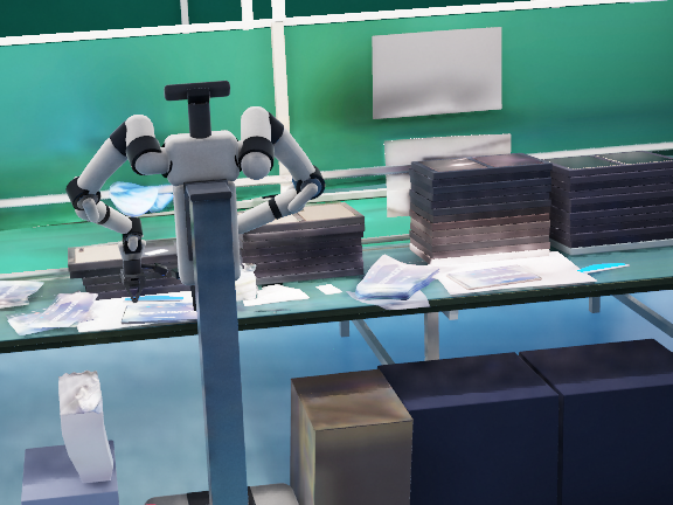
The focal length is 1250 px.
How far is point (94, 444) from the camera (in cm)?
365.5
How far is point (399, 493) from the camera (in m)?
3.69
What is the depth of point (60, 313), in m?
3.88
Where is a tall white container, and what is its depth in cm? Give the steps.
Position in the image: (95, 462)
Opposite edges: (74, 372), (93, 481)
Size in pixels = sqrt((93 - 74)**2 + (481 - 372)**2) = 111 px
Physical size ~ 33.0 cm
Distance from the camera = focal length * physical size / size in pixels = 1250 * 33.0 / 111 = 371.6 cm
